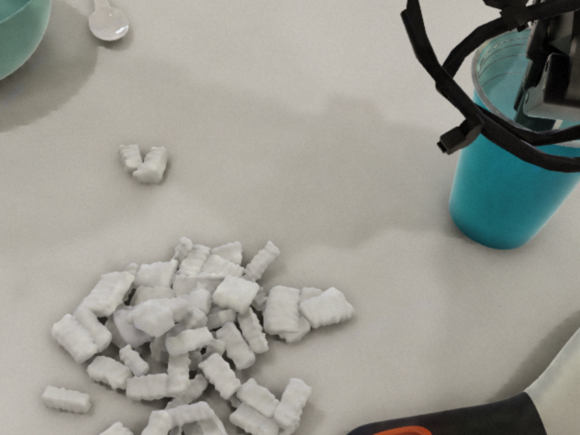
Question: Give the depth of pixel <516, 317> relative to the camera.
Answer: 42.5 cm

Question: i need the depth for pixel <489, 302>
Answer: 43.0 cm

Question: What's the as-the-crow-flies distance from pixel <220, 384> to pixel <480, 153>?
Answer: 19.5 cm

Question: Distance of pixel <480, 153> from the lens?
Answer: 40.0 cm

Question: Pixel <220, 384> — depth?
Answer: 36.8 cm

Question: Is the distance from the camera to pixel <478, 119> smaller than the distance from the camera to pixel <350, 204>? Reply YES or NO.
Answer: YES

